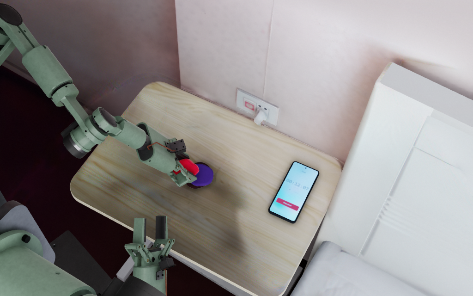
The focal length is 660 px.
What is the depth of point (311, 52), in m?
1.47
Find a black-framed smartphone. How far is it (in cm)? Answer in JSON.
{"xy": [292, 189], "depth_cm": 165.8}
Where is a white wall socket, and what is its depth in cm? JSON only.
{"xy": [247, 102], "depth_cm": 171.8}
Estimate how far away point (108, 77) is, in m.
2.28
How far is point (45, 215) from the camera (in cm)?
236.5
